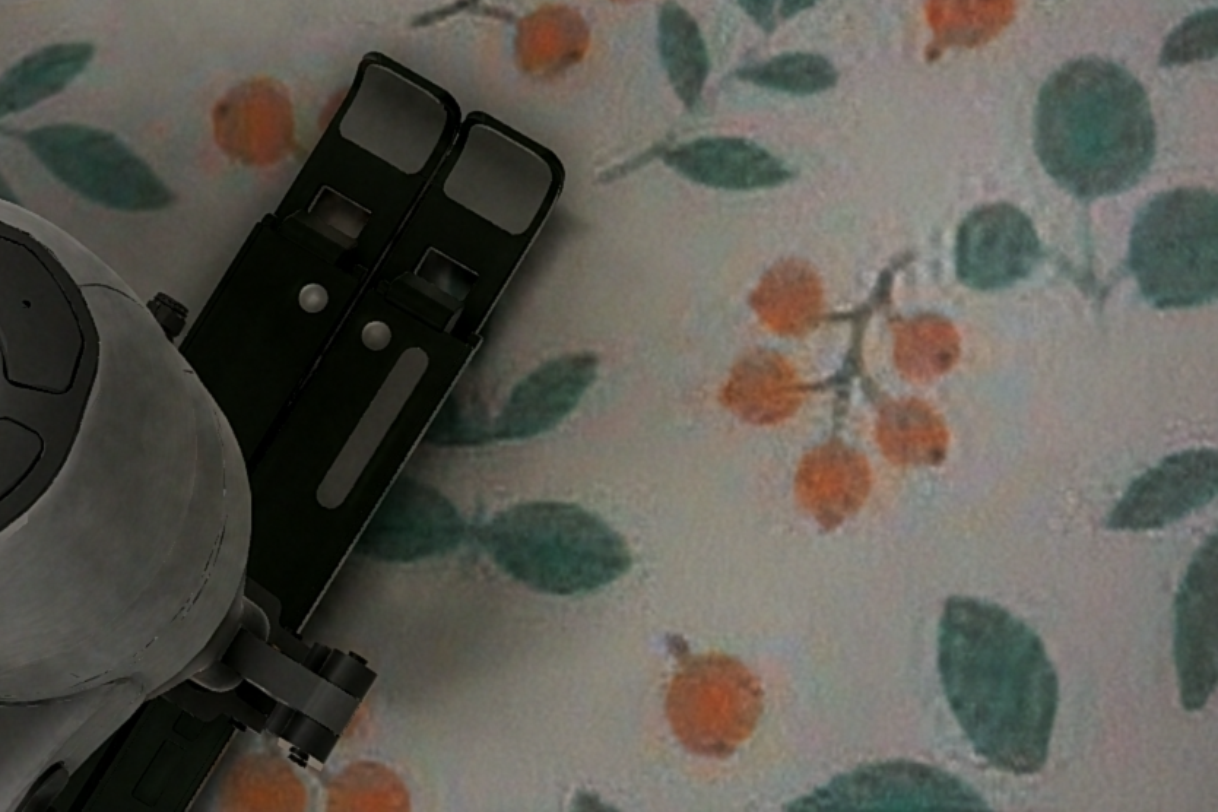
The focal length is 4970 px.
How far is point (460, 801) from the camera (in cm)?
123.9
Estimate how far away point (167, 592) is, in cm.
101.5
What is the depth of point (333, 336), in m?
1.26
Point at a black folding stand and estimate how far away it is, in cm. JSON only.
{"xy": [408, 329], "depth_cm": 124.2}
